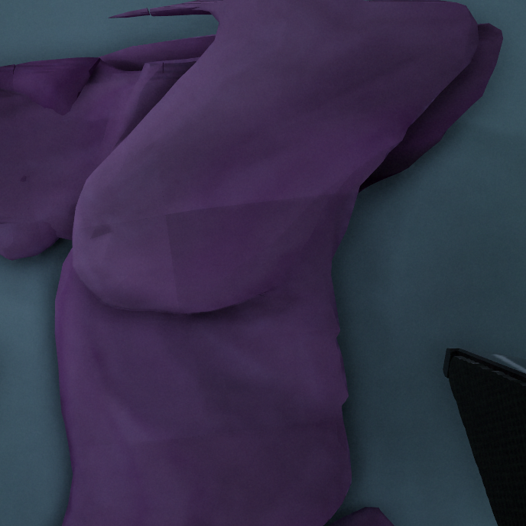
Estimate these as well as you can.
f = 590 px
In the gripper's forward direction, the gap from the tips to point (x=34, y=224) measures 2 in.
The alignment correction needed for point (x=34, y=224) in the gripper frame is 2 in left and 0 in up.
The straight-line distance between the gripper tips and point (x=261, y=432) is 1 in.
Right now, point (x=212, y=220) is 1 in from the gripper tips.
